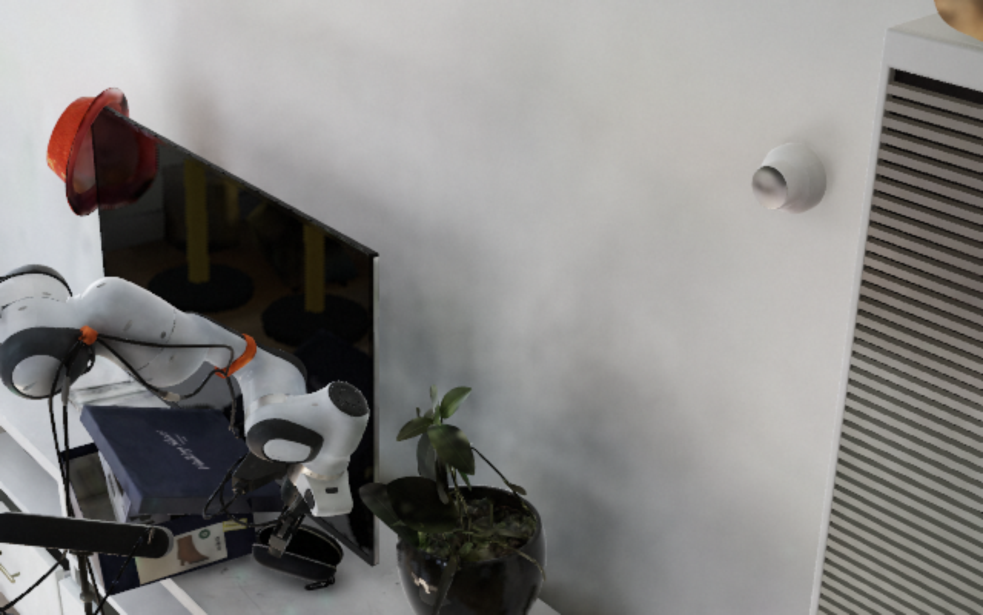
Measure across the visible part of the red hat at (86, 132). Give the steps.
Real size ~ 21.0 cm
Opposite edges: (66, 195), (100, 92)
Size in the image = sqrt((100 - 66)**2 + (195 - 92)**2) = 108 px
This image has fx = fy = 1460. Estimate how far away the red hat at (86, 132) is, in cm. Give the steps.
Depth = focal length * real size / size in the image = 1460 * 21.0 / 108 = 283.9 cm
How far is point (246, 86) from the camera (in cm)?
281.9
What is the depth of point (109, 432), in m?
2.553
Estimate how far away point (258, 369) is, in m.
2.207
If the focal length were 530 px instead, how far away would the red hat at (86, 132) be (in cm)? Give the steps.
Depth = focal length * real size / size in the image = 530 * 21.0 / 108 = 103.1 cm
